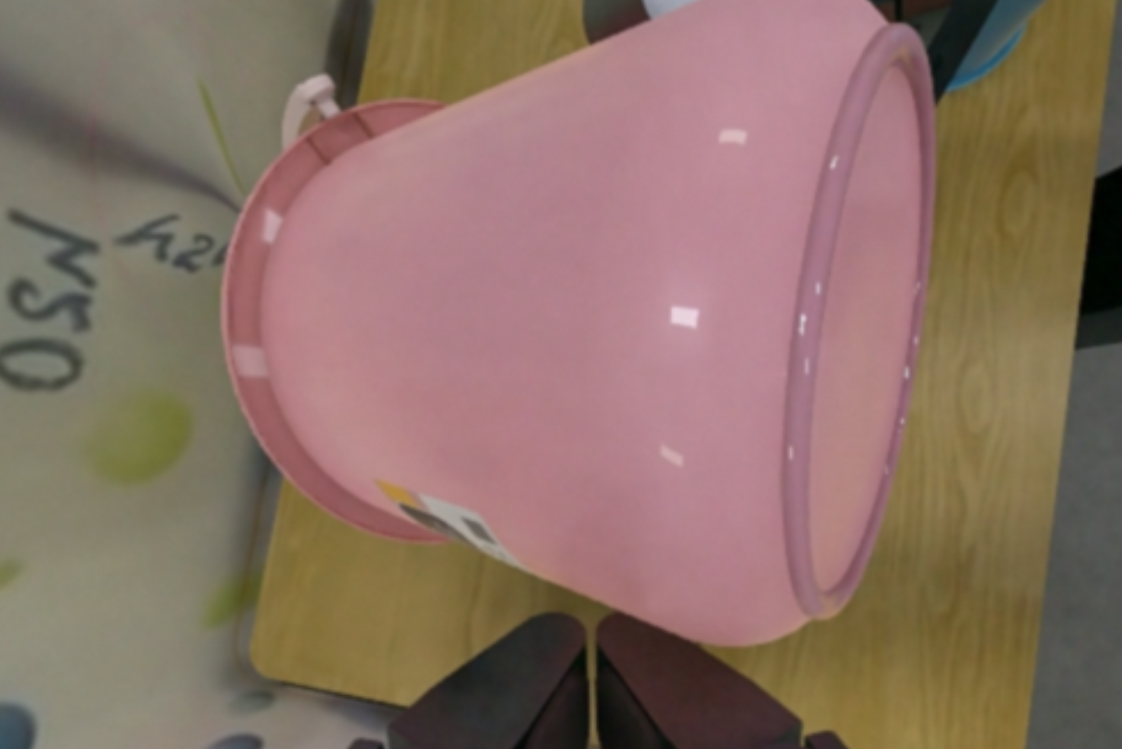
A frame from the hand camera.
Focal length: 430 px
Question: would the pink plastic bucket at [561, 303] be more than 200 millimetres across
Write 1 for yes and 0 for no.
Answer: 0

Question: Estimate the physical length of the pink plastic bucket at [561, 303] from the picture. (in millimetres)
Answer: 237 millimetres

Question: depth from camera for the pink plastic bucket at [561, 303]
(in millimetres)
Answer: 68 millimetres

